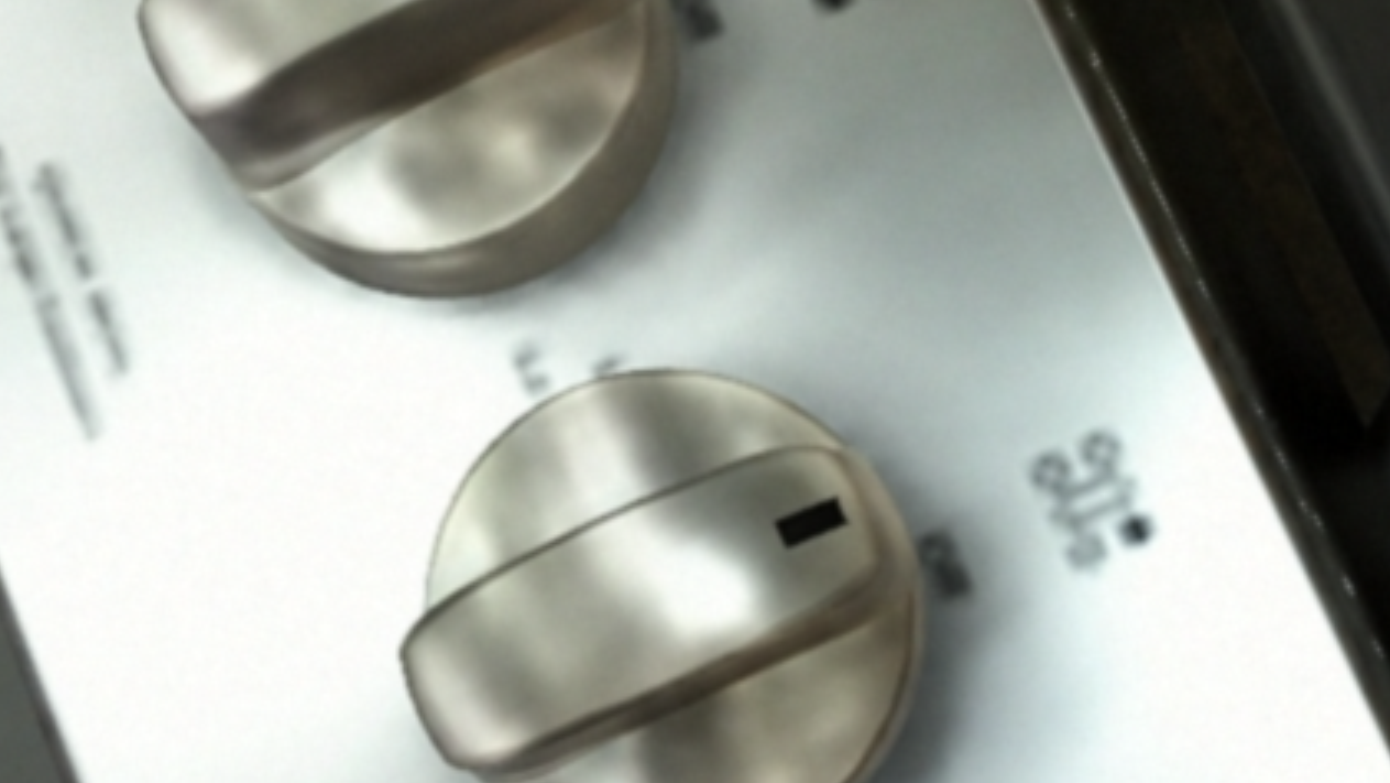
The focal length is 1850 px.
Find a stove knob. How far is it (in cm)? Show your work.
Location: (761, 669)
Edge pixels: (462, 482), (881, 762)
Span in pixels = √((881 - 462)² + (762 - 482)²) = 504 px
True span ≈ 5.0 cm
Depth = focal length · true span / span in pixels = 1850 · 5.0 / 504 = 18.4 cm
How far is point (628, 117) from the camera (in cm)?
18.9
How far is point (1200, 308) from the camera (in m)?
0.206
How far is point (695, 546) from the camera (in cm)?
16.2
